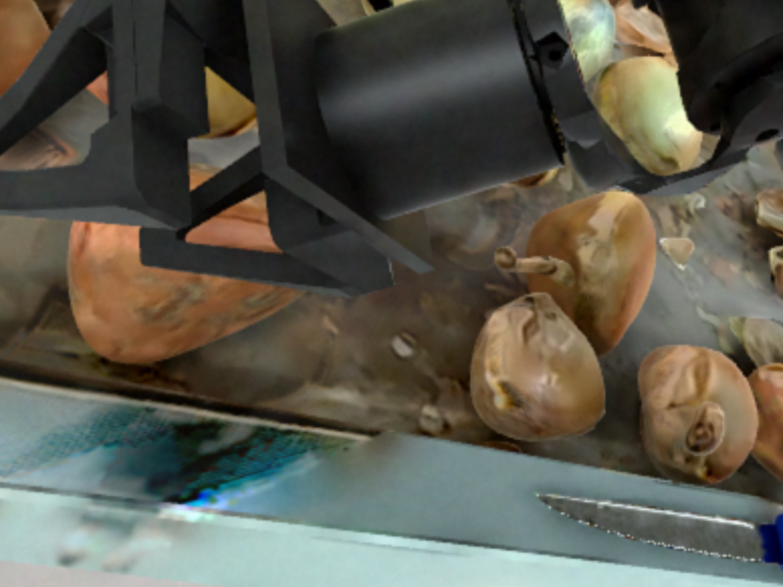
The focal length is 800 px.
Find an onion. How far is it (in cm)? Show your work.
Position in the image: (545, 358)
Edge pixels: (515, 300), (550, 439)
Span in pixels = sqrt((550 - 515)**2 + (439 - 300)**2) = 143 px
Real span ~ 7.1 cm
Distance from the camera = focal length * real span / span in pixels = 800 * 7.1 / 143 = 39.7 cm
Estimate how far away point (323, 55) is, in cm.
20.9
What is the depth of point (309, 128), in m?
0.193
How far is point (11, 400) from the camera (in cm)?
28.9
